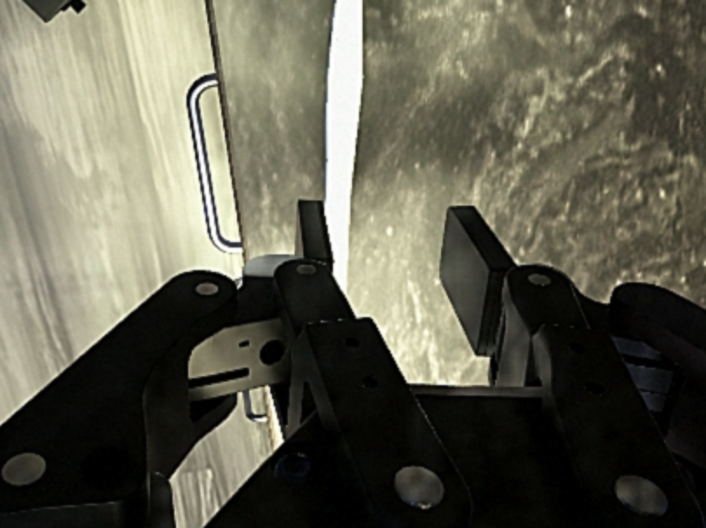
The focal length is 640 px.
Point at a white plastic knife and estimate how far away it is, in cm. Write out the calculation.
Position in the image: (340, 180)
Opposite edges: (324, 129), (357, 131)
Size in pixels = √((357 − 324)² + (131 − 129)²) = 33 px
Real size ≈ 1.2 cm
Distance from the camera = focal length × real size ÷ size in pixels = 640 × 1.2 ÷ 33 = 23.3 cm
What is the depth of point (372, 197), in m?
0.24
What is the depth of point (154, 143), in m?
1.09
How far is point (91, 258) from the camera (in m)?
1.16
